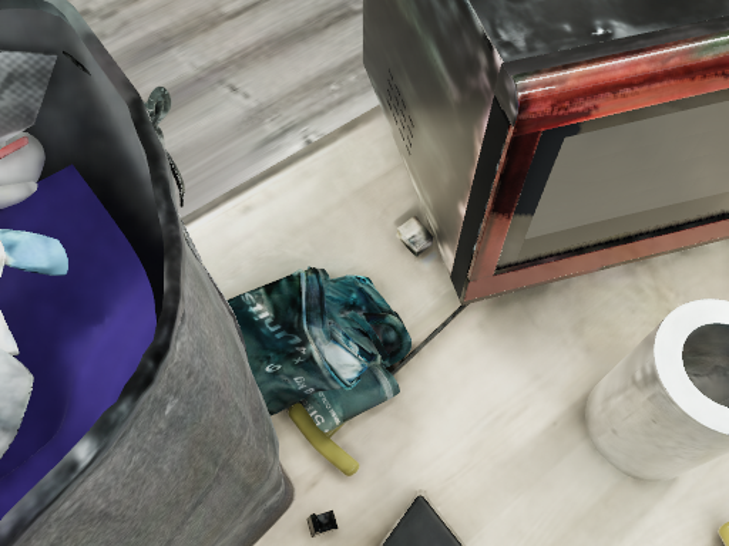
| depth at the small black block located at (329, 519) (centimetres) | 54.1 |
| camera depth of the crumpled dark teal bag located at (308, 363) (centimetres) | 53.8 |
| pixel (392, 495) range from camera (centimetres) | 55.3 |
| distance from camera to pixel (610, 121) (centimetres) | 43.1 |
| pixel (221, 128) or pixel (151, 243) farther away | pixel (221, 128) |
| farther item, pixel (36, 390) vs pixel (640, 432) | pixel (640, 432) |
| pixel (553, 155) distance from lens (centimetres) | 44.6 |
